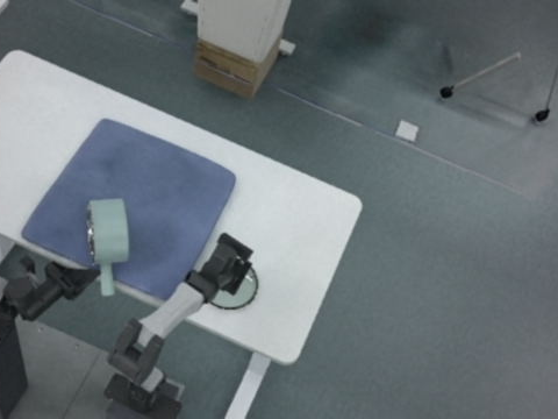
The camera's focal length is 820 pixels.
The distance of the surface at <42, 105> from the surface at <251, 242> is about 0.77 metres.
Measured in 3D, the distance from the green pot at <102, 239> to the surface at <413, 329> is 1.47 metres.
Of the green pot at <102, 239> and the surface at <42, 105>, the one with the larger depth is the surface at <42, 105>.
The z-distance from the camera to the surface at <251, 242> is 2.33 metres.
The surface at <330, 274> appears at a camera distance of 2.31 metres.
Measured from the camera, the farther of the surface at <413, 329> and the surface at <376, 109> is the surface at <376, 109>.
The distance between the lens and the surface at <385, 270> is 3.25 metres.
